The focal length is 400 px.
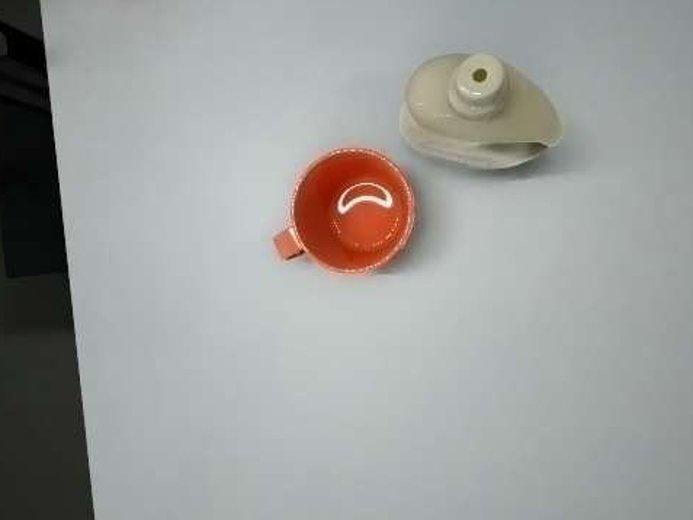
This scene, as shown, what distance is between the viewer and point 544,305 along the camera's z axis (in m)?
0.207

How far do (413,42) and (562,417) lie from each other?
0.670 feet

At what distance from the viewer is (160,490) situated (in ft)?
0.896

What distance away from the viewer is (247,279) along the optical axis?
24.5 cm

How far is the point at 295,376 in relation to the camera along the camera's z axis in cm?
24.2

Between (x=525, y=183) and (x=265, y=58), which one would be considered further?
(x=265, y=58)

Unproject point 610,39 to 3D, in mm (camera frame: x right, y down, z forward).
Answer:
(119, -100, 193)

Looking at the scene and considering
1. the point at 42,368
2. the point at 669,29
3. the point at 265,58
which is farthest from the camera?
the point at 42,368

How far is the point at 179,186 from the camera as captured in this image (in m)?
0.253

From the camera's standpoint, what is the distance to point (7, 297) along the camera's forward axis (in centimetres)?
118.7

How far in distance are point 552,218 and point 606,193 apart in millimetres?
24

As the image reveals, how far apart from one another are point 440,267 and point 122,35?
26.1cm

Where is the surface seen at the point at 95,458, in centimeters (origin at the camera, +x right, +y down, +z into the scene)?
(-19.2, 15.1, 28.7)

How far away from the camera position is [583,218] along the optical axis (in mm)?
200

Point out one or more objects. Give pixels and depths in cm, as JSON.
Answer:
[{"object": "orange mug", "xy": [361, 215], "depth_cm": 22.2}, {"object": "soap bottle", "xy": [429, 108], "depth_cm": 13.9}]

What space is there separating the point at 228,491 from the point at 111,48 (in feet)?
1.029

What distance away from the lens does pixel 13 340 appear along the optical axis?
1.193 metres

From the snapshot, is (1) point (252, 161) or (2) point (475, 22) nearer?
(2) point (475, 22)
